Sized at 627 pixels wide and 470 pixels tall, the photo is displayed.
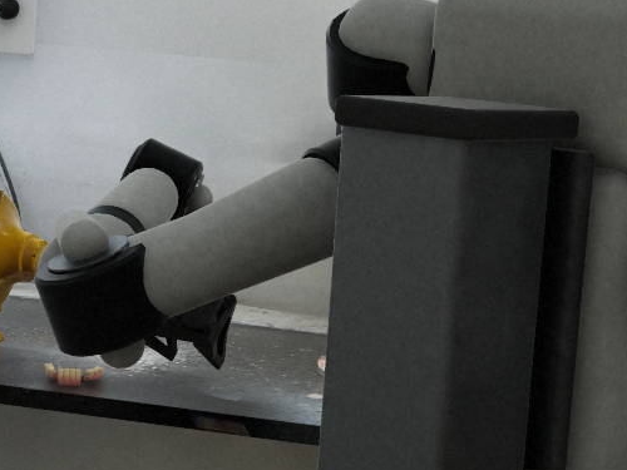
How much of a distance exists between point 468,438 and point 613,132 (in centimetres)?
22.7

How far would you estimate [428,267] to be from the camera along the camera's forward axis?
1046 mm

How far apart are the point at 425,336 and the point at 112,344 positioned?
28.5 cm

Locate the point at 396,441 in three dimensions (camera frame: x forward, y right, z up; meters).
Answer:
(1.069, 0.053, -0.131)

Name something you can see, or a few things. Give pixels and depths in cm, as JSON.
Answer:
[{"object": "power cord", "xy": [9, 8], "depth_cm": 218.2}]

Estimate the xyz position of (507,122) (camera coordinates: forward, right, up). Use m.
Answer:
(1.043, 0.120, 0.070)

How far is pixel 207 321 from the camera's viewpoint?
63.94 inches

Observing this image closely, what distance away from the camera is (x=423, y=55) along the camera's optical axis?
122.9 centimetres

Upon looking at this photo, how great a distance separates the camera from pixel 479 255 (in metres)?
1.047

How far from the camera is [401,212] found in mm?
1057

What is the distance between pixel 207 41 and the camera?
2.141m

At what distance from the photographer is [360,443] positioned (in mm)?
1088

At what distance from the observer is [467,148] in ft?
3.360

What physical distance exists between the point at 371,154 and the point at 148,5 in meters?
1.141
